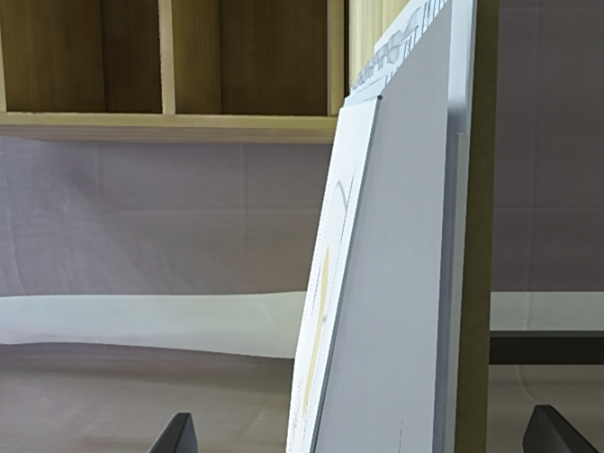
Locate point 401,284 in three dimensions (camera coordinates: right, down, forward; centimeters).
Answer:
(2.0, 1.1, 11.1)

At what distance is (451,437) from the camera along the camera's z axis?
0.376 ft

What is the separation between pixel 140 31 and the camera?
0.76m

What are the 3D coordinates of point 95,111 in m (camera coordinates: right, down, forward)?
(-0.265, -0.148, 0.741)

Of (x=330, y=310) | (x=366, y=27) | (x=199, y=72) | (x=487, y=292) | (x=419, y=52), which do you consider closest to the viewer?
(x=419, y=52)

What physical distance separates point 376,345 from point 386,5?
16.6cm

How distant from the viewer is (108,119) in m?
0.53

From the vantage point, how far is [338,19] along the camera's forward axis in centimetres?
51.1

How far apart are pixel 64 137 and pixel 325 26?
35.9 centimetres

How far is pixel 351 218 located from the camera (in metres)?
0.11

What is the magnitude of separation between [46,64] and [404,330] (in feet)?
1.98

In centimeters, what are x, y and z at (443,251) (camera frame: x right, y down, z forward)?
(3.0, 0.5, 12.2)

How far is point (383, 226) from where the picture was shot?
4.31 inches

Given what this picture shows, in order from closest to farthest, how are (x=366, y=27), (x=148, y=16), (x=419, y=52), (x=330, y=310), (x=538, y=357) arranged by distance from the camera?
(x=419, y=52)
(x=330, y=310)
(x=366, y=27)
(x=538, y=357)
(x=148, y=16)

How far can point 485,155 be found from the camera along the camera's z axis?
166mm

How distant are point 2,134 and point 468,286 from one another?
0.65m

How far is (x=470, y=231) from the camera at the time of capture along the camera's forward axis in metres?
0.17

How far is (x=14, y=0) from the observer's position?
54.7 centimetres

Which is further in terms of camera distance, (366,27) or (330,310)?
(366,27)

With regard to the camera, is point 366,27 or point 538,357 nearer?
point 366,27

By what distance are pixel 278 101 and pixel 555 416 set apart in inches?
27.17

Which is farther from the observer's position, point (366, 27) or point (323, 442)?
point (366, 27)

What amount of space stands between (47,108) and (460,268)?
1.959 ft
